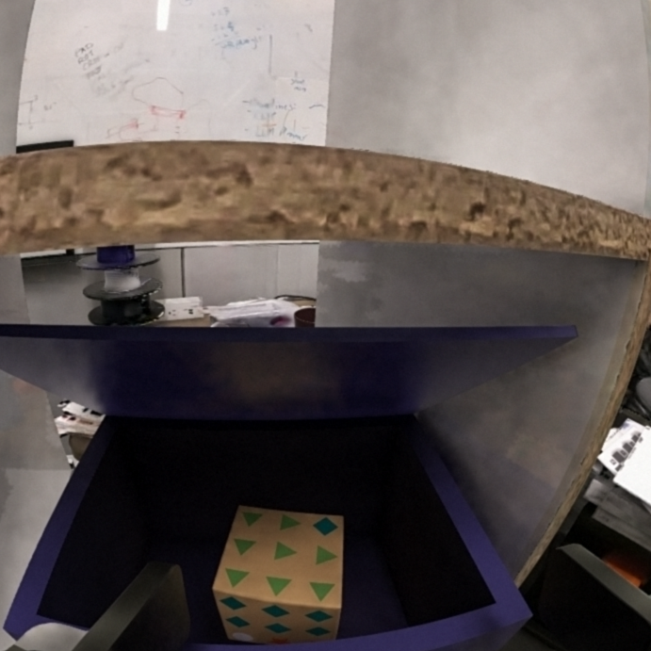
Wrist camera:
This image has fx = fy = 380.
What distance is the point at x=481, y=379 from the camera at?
0.132 m
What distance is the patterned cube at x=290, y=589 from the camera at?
0.140 m
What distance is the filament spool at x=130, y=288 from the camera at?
0.800 m
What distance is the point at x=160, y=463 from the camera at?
0.192 m
